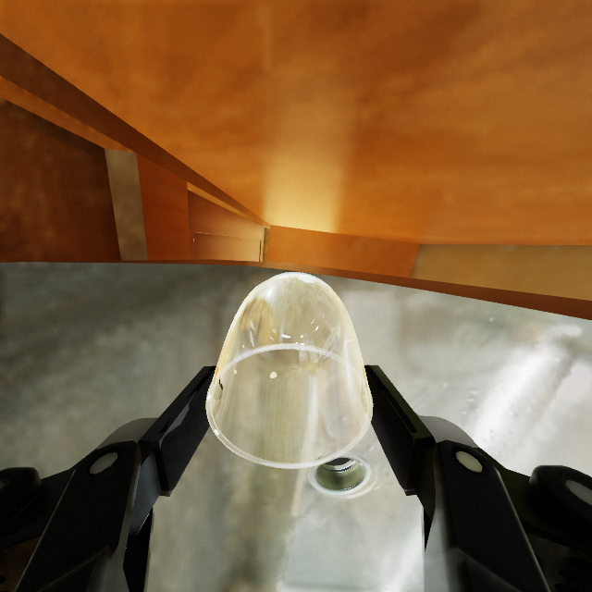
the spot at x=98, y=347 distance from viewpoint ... 7 cm.
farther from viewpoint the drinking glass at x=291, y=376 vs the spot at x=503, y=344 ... The spot at x=503, y=344.
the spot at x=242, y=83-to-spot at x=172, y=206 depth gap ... 8 cm.
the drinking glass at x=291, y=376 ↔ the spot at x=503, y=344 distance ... 27 cm.
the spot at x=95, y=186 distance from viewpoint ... 11 cm.
